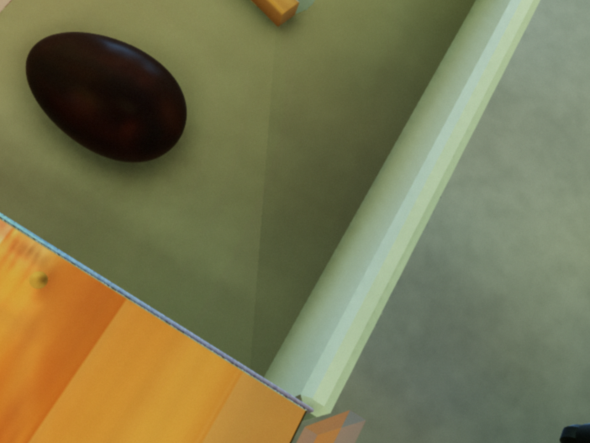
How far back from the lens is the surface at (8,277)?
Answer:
15.6 centimetres
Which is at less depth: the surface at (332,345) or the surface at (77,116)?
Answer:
The surface at (332,345)
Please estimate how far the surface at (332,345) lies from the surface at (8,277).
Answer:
7.5 centimetres
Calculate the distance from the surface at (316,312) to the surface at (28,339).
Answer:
9.4 centimetres
